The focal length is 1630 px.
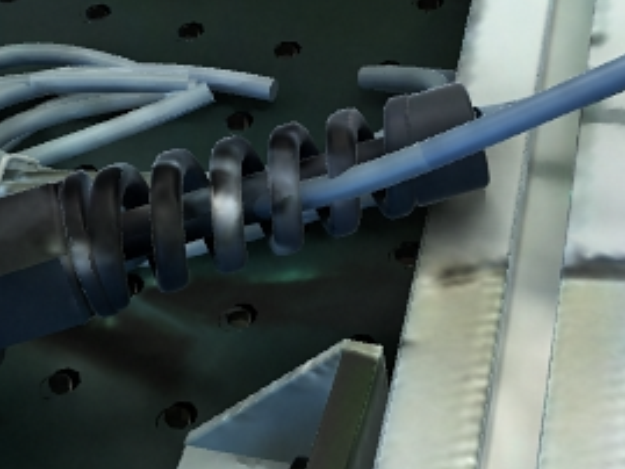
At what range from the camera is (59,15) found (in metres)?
0.394

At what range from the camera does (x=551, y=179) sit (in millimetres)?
295

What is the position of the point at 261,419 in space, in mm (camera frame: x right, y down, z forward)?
(-9, 31, 279)

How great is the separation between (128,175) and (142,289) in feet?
0.196

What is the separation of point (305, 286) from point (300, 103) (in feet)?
0.178

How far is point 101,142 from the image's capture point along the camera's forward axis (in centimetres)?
35.9

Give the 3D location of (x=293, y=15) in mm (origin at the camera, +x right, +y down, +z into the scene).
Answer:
(-4, -52, 382)

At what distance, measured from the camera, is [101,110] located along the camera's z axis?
36.4 cm

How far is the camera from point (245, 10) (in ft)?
1.265

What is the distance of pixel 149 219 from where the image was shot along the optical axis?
272 mm

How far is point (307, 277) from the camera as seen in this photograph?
32.5 cm

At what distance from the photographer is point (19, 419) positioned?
311 millimetres
